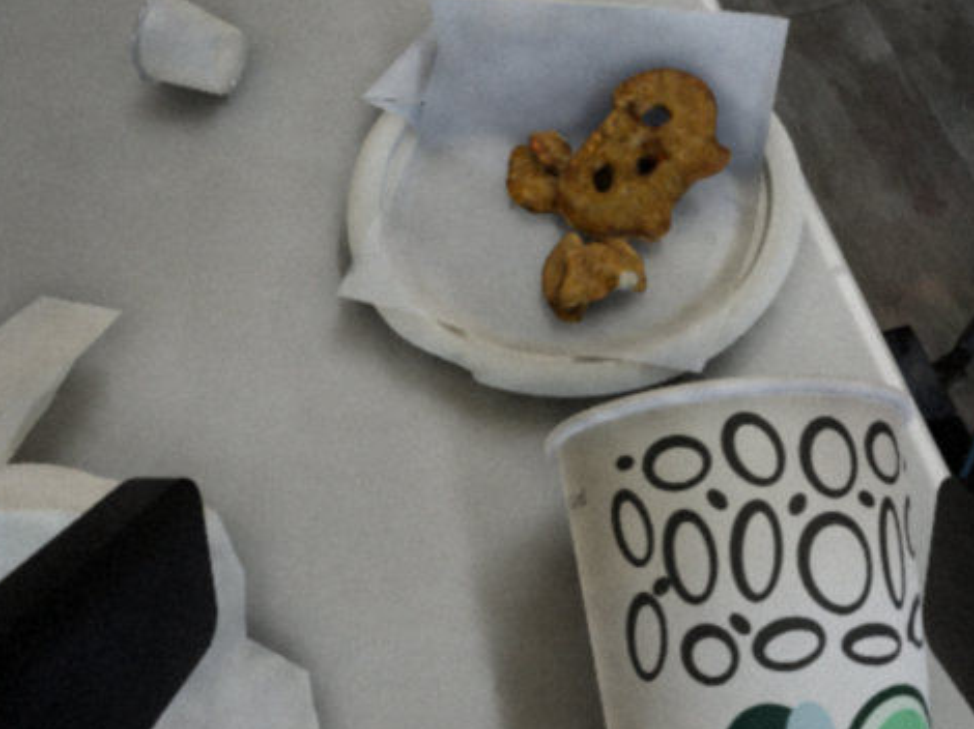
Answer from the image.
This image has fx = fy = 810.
Relative to the jaws and in their own frame, pixel (168, 146) is 15.0 cm left, 4.2 cm up and 21.4 cm forward.
Compared with the jaws, the paper cup at (798, 514) is off to the right.
The sideways correction needed to align the end effector with the golden-brown food chunk at (556, 272) is 0.4 cm left.
Right now, the golden-brown snack at (691, 150) is 17.9 cm from the gripper tips.
Along its own axes, the gripper should go toward the napkin at (461, 199) by 3.7 cm left and 2.5 cm up.
Measured from the camera, the napkin at (461, 199) is 27.8 cm away.
From the hand's current position, pixel (162, 1) is to the left.
